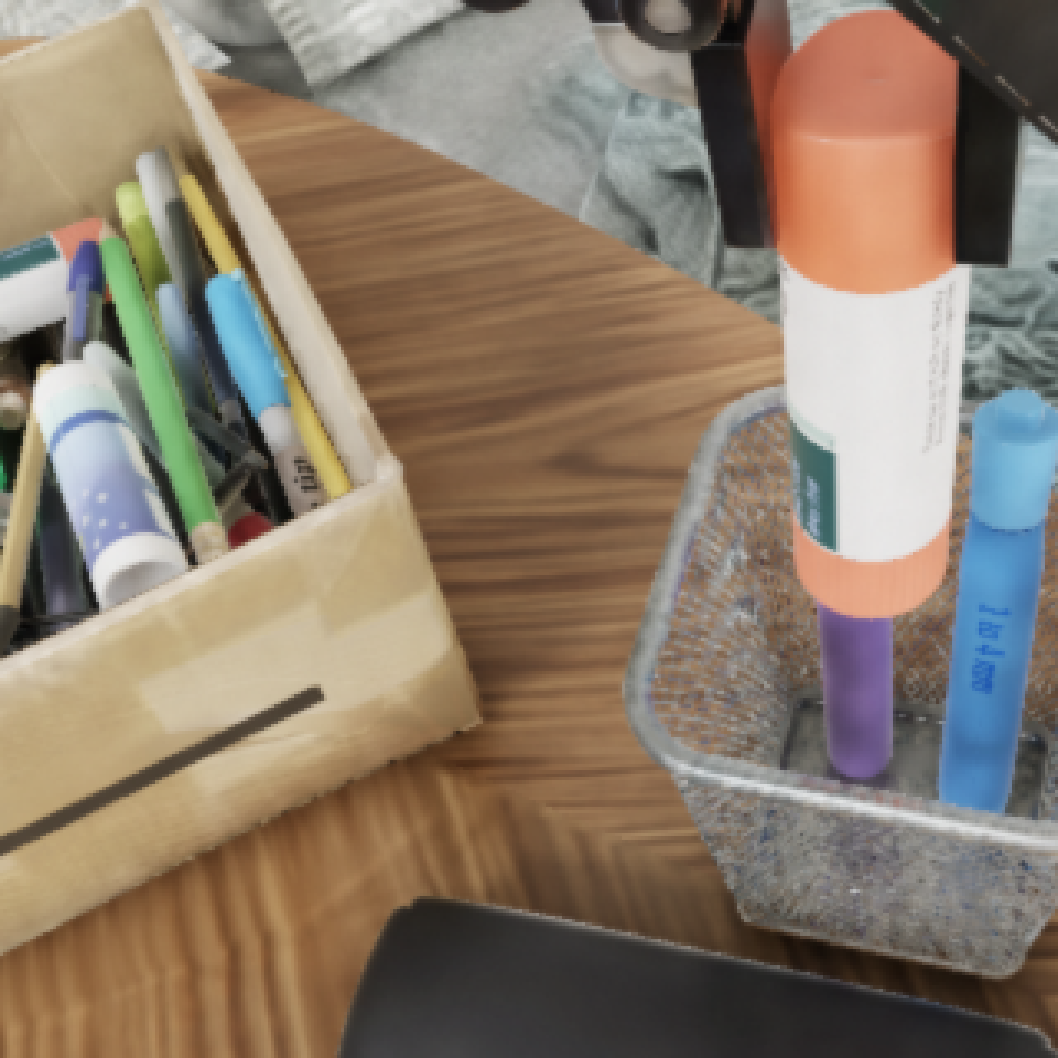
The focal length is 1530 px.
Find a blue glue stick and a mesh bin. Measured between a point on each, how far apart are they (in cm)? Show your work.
Blue glue stick: at (90, 487), depth ≈ 39.1 cm
Mesh bin: at (824, 808), depth ≈ 27.9 cm
Offset in the image plane ≈ 17.9 cm
Depth offset = 39.1 - 27.9 = 11.2 cm
Total distance = sqrt(offset in the image plane^2 + depth offset^2) = sqrt(17.9^2 + 11.2^2) = 21.1 cm
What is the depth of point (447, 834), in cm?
40.6
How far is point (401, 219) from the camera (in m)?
0.566
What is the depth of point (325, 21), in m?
1.293
